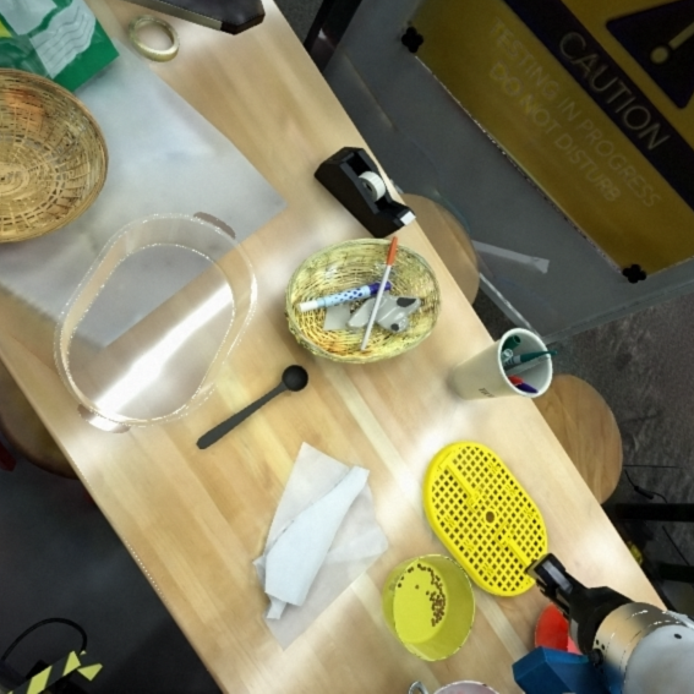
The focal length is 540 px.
Input: Does the black tape dispenser @ (342,178) have a width larger than 0.1 m? (Y/N)
Output: N
Input: Could you tell me the width of the yellow green bowl @ (453,632)? Answer in m.
Output: 0.121 m
Input: I'm wondering how far the yellow strainer insert @ (446,454) is from the black tape dispenser @ (342,178). Answer in m.
Output: 0.419 m
Input: At what distance from the camera does the yellow strainer insert @ (446,454) appear? Answer in m.
Output: 0.765 m
Input: From end to end, how long is the black tape dispenser @ (342,178)? Answer in m.
Output: 0.145 m
Input: Depth reading at the black tape dispenser @ (342,178)? Answer in m.
Output: 0.776 m
